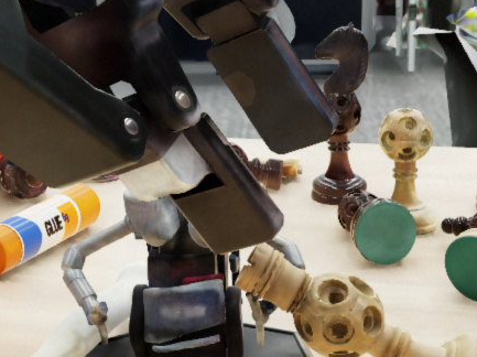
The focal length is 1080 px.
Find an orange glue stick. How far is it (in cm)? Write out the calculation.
Position in the image: (51, 213)
Edge pixels: (14, 215), (35, 255)
Size in pixels = sqrt((35 - 14)^2 + (255 - 215)^2) = 45 px
Physical size ≈ 2.0 cm
Depth = focal length * physical size / size in pixels = 1080 * 2.0 / 45 = 48.0 cm
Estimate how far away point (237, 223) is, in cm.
26.6
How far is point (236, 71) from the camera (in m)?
0.294
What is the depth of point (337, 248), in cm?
48.9
